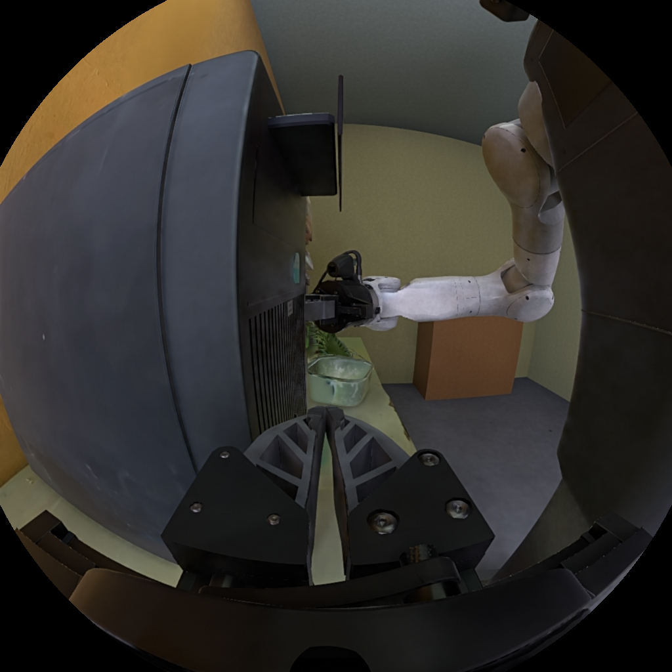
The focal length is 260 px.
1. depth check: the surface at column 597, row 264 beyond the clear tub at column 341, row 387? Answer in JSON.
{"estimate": false}
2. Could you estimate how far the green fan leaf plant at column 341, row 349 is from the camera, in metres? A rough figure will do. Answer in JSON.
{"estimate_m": 0.76}
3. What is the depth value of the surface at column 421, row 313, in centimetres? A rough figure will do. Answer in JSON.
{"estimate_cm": 45}
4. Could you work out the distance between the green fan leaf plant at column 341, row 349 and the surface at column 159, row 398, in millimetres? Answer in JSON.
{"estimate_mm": 671}
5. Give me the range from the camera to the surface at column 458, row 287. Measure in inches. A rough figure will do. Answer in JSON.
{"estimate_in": 17}
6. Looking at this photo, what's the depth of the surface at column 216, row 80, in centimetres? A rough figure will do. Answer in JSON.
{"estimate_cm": 7}
